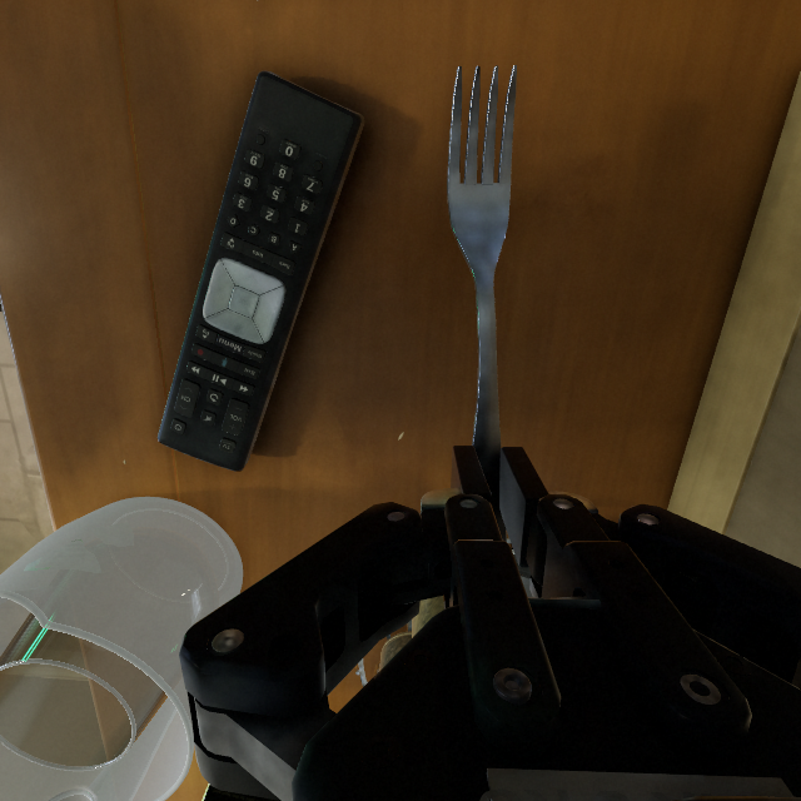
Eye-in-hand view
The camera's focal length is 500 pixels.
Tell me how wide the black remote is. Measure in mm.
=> 48
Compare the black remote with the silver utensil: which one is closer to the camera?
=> silver utensil
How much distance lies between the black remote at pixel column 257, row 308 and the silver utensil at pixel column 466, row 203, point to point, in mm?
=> 116
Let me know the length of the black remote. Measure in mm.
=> 187
